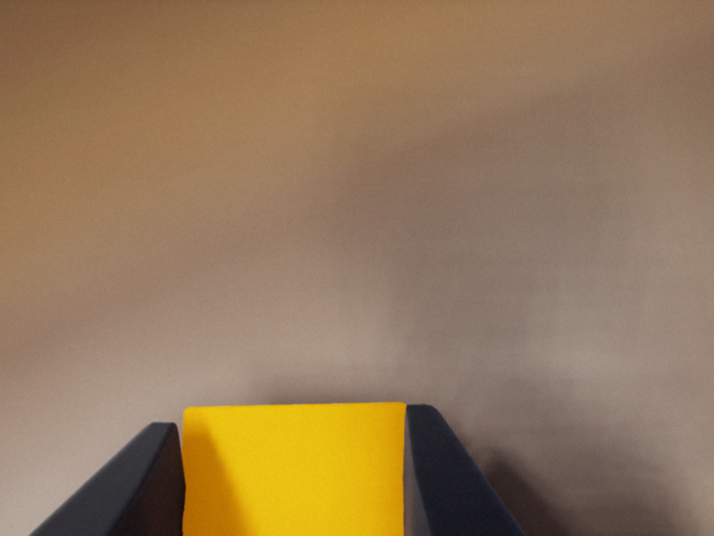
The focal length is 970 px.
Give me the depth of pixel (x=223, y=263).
I'd say 6.1 inches.
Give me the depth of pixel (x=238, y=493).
I'd say 4.3 inches.
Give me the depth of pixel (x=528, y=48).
I'd say 6.5 inches.
